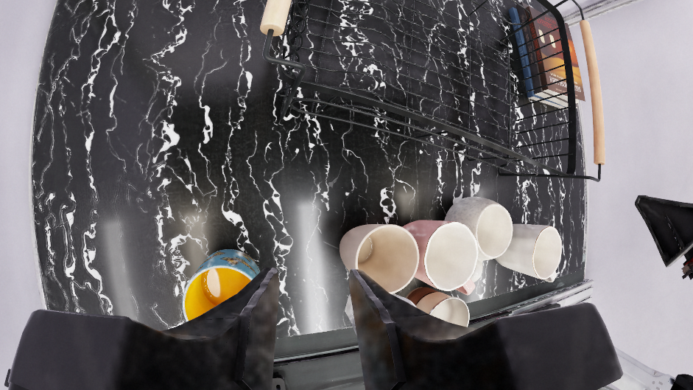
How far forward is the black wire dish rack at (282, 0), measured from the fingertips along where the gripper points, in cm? Measured along the approach axis, the fingertips are short of the black wire dish rack at (282, 0) by 17.6 cm.
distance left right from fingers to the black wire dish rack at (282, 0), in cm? For the fingers to line up with the black wire dish rack at (282, 0), the hand should shift 2.0 cm left.
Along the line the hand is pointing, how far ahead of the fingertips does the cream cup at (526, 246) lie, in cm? The axial distance from the jaws to the cream cup at (526, 246) is 15.6 cm.
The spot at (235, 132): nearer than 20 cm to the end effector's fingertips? No.
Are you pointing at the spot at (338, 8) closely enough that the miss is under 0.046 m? No.
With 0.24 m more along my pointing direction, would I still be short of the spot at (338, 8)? Yes.
